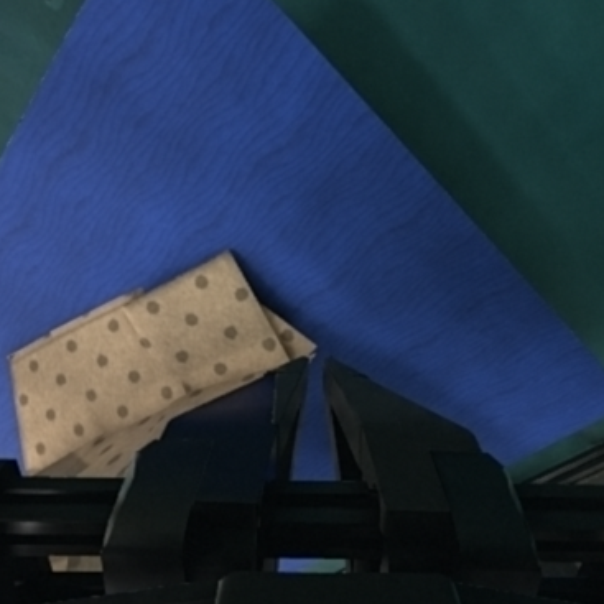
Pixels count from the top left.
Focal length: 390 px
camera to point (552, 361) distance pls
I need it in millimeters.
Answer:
That's 278 mm.
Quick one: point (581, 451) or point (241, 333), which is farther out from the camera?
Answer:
Looks like point (581, 451).
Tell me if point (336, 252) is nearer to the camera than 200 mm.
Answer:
no
